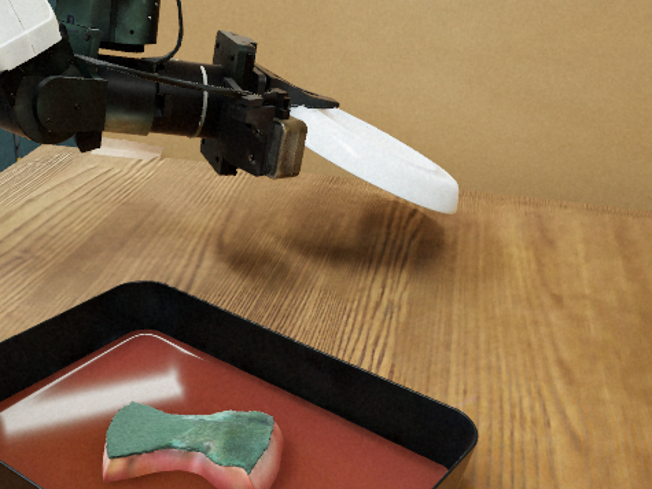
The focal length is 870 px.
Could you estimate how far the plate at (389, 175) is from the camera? 653 mm
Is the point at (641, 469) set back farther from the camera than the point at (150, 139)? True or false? false
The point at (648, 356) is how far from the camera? 630 mm
